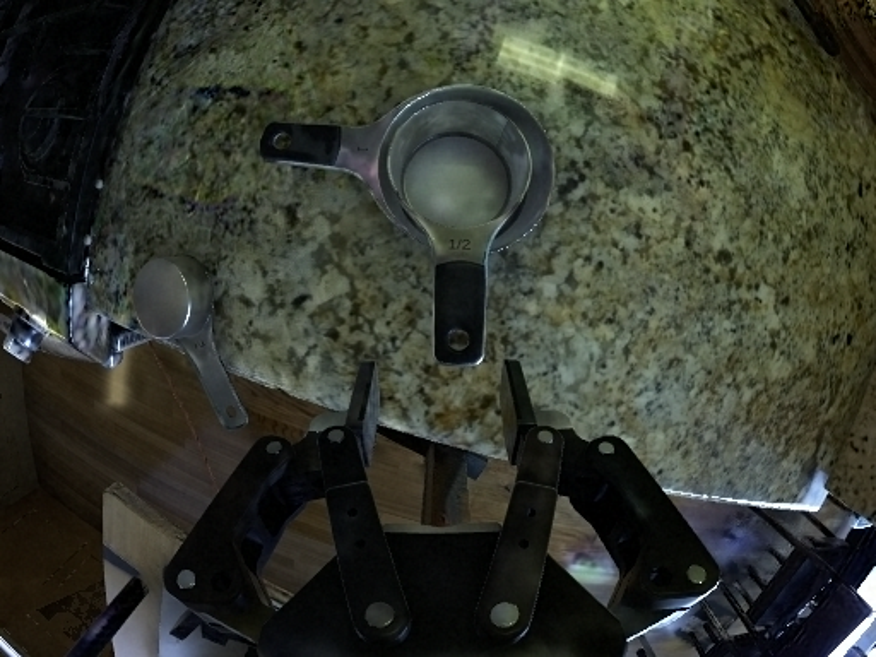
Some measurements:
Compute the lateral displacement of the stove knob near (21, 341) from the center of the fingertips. left 39.5cm
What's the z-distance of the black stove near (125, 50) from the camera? ~18.5cm
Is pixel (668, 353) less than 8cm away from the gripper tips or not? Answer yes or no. no
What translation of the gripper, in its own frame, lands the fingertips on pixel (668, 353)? right 15.6cm / down 3.9cm / forward 6.9cm
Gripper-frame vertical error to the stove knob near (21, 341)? down 2.9cm
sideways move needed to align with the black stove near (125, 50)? left 24.2cm
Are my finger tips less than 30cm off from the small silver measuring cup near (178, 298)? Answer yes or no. yes
